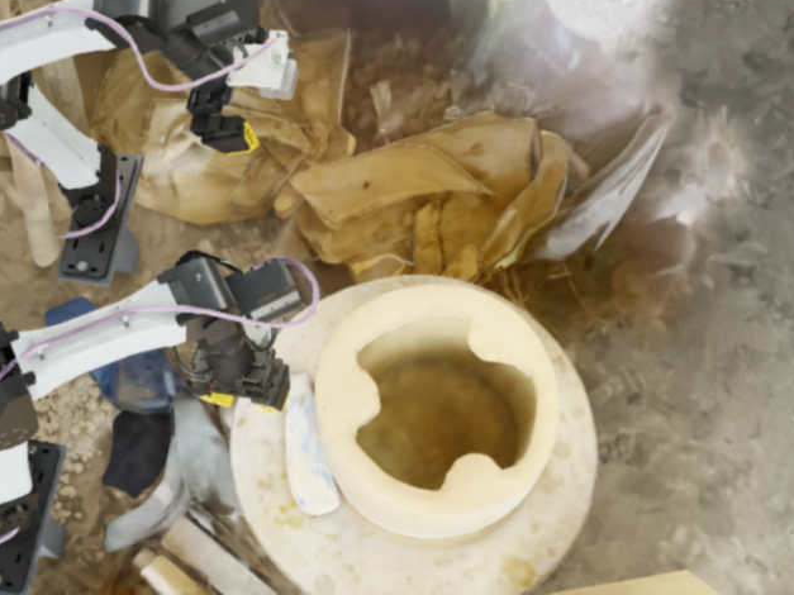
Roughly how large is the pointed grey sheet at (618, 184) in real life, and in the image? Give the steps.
True size ≈ 24.1 cm
Edge pixels: (545, 260), (664, 137)
Size in pixels = sqrt((664 - 545)^2 + (260 - 137)^2) = 171 px
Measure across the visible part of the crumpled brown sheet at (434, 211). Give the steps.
True size ≈ 38.4 cm
Edge pixels: (316, 250), (567, 168)
Size in pixels = sqrt((567 - 316)^2 + (250 - 168)^2) = 264 px
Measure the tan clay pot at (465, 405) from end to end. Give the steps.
True size ≈ 29.4 cm
Edge pixels: (413, 286), (463, 534)
Size in pixels = sqrt((463 - 413)^2 + (534 - 286)^2) = 253 px
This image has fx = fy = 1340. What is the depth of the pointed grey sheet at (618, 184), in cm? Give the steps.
Distance = focal length * true size / size in pixels = 1340 * 24.1 / 171 = 188.9 cm
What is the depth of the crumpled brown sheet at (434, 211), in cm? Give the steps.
Distance = focal length * true size / size in pixels = 1340 * 38.4 / 264 = 194.9 cm
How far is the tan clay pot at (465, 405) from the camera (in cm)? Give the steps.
Distance = focal length * true size / size in pixels = 1340 * 29.4 / 253 = 155.7 cm
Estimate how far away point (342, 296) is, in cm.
182.1
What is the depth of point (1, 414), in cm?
139.2
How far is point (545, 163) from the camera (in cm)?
197.6
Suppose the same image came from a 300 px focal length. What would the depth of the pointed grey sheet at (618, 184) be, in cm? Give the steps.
Distance = focal length * true size / size in pixels = 300 * 24.1 / 171 = 42.3 cm
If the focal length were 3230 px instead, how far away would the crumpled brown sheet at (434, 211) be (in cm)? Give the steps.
Distance = focal length * true size / size in pixels = 3230 * 38.4 / 264 = 469.8 cm
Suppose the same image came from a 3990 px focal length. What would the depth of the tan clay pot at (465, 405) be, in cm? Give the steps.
Distance = focal length * true size / size in pixels = 3990 * 29.4 / 253 = 463.7 cm
